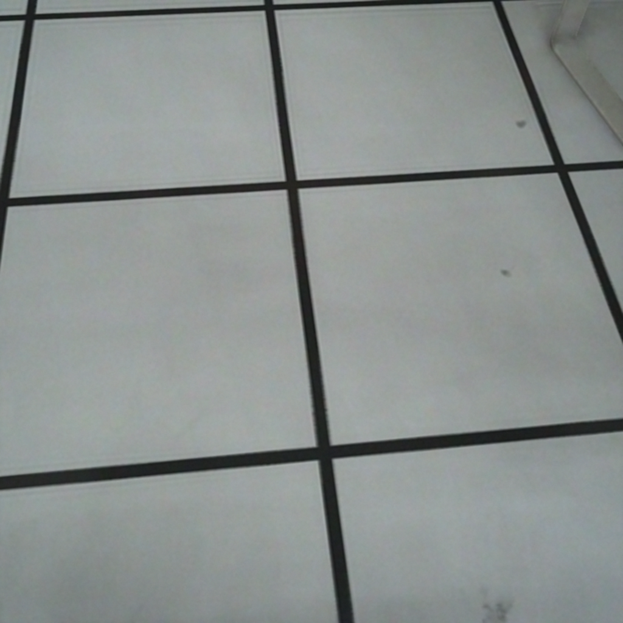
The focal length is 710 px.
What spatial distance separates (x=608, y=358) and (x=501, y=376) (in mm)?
35

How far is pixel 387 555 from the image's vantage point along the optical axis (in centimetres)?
18.8

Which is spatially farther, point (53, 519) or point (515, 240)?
point (515, 240)

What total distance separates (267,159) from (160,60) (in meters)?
0.07

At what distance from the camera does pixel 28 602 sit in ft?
0.59

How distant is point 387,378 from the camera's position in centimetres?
21.4

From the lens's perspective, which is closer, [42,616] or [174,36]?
[42,616]

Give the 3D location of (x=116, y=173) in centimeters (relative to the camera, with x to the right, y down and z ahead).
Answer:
(-6.9, -4.9, 25.3)

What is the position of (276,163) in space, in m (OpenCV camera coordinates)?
(-0.013, -0.053, 0.258)

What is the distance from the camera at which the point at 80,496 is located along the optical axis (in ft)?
0.63

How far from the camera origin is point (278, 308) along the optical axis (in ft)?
0.74

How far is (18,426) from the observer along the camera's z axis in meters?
0.20

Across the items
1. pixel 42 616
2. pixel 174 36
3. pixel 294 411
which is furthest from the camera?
pixel 174 36

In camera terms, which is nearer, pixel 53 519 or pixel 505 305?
pixel 53 519

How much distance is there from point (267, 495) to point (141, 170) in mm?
127

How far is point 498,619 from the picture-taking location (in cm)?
18.0

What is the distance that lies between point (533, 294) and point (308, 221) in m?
0.08

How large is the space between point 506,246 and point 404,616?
12.5 centimetres

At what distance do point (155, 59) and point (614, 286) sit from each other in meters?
0.19

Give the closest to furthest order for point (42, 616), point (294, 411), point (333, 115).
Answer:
1. point (42, 616)
2. point (294, 411)
3. point (333, 115)

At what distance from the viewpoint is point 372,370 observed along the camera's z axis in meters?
0.22

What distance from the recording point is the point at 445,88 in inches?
11.09

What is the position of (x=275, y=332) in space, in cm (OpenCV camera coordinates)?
(-1.1, 0.7, 22.1)
